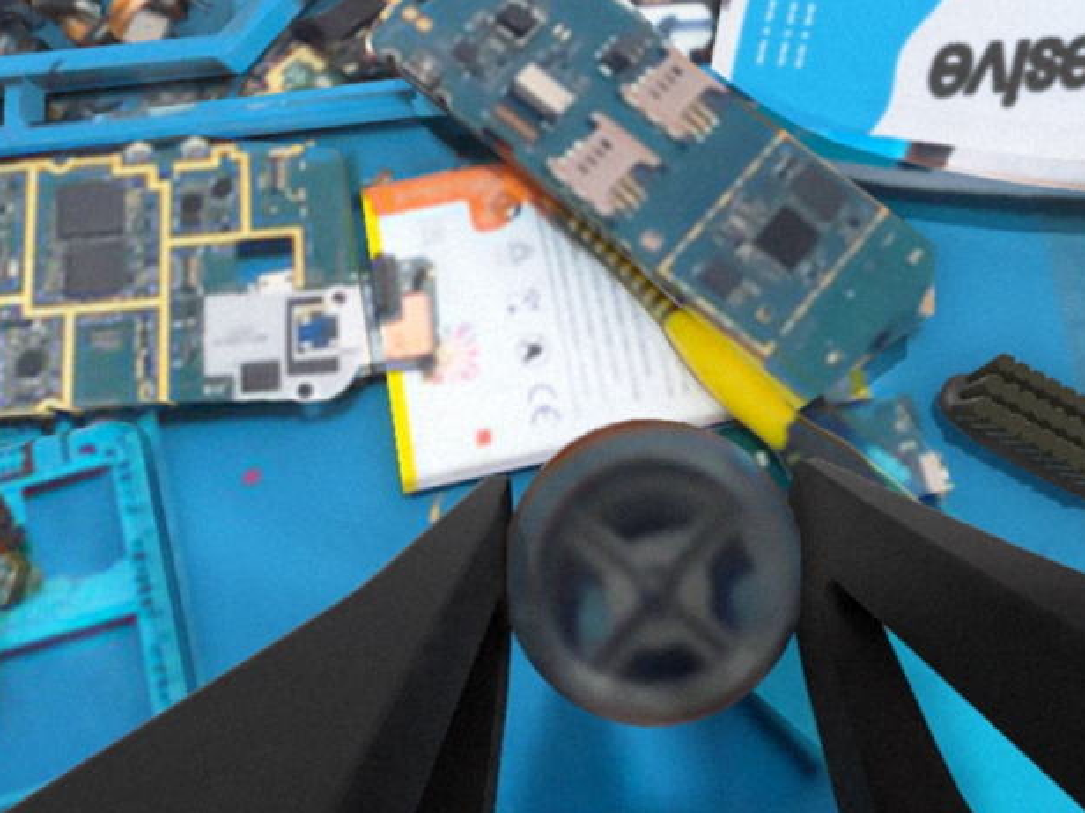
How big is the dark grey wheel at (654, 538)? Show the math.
Physical size ~ 3.6 cm
Edges: (654, 419), (654, 726)
Size in the image = 726 - 419 = 307 px
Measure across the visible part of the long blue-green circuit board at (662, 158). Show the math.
Physical size ~ 3.9 cm
Edges: (599, 235), (724, 86)
Size in the image = sqrt((724 - 599)**2 + (235 - 86)**2) = 194 px
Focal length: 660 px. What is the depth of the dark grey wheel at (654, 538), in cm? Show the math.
Distance from the camera = focal length * physical size / size in the image = 660 * 3.6 / 307 = 7.7 cm
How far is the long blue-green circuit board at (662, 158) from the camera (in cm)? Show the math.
Distance from the camera = focal length * physical size / size in the image = 660 * 3.9 / 194 = 13.3 cm
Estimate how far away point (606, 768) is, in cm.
12.6
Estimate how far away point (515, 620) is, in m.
0.077
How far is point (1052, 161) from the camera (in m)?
0.123
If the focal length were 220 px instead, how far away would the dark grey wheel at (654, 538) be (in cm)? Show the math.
Distance from the camera = focal length * physical size / size in the image = 220 * 3.6 / 307 = 2.6 cm
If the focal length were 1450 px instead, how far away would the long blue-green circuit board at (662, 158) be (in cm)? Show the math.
Distance from the camera = focal length * physical size / size in the image = 1450 * 3.9 / 194 = 29.1 cm
